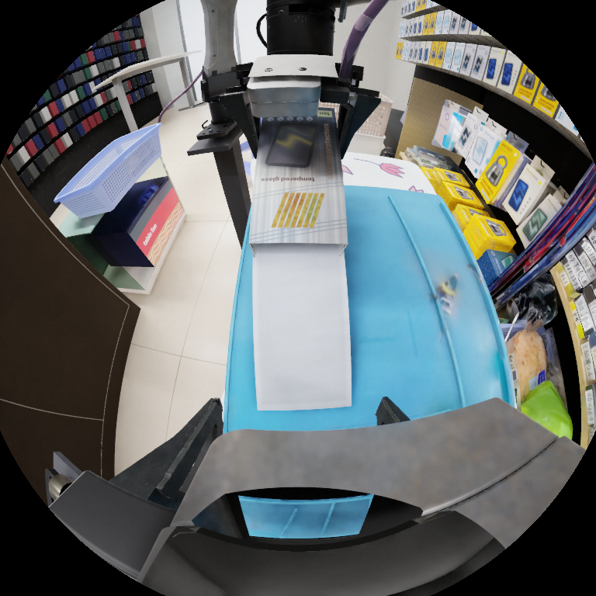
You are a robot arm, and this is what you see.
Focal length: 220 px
Question: So how far is the pale rectangular sheet at pixel (312, 375) from the black bag at pixel (531, 316)?
Answer: about 59.8 cm

Question: Judging from the image, how far is the white patterned table at pixel (391, 175) from the blue plastic basket at pixel (89, 195)?
Answer: about 73.7 cm

Question: Ranking the white patterned table at pixel (391, 175) and the pale rectangular sheet at pixel (312, 375) by distance from the camera, which comes out farther?
Answer: the white patterned table

Question: So how far away from us is the blue plastic basket at pixel (89, 195) in this picture?
Answer: about 37.8 cm

Question: I'm trying to tell which is farther from the camera, point (497, 378) or the black bag at pixel (531, 316).
Answer: the black bag at pixel (531, 316)

Question: Depth reading at point (382, 343)?
Answer: about 19.4 cm

